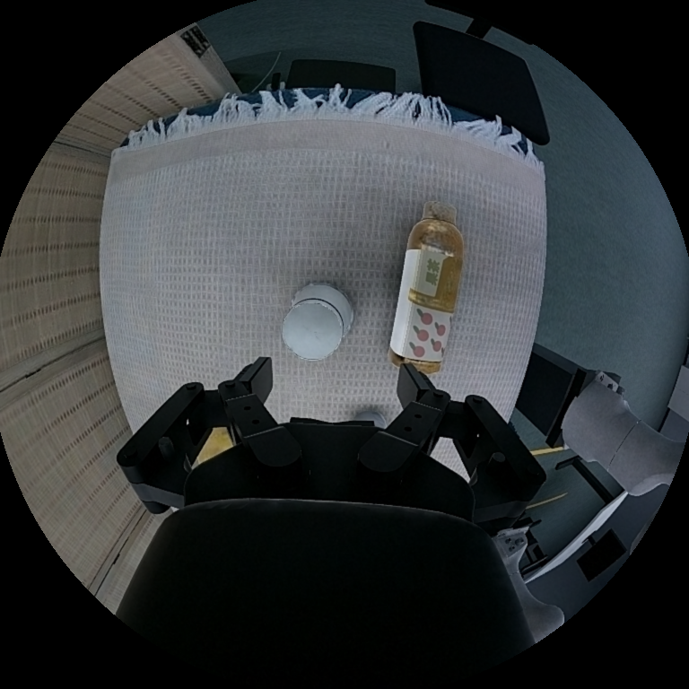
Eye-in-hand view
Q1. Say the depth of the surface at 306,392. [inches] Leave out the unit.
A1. 12.3

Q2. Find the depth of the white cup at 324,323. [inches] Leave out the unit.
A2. 7.9

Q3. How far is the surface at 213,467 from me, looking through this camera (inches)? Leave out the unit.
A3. 2.2

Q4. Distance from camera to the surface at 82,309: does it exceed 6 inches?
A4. yep

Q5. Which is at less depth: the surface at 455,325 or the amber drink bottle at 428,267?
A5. amber drink bottle at 428,267

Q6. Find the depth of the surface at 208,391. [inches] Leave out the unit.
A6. 4.1

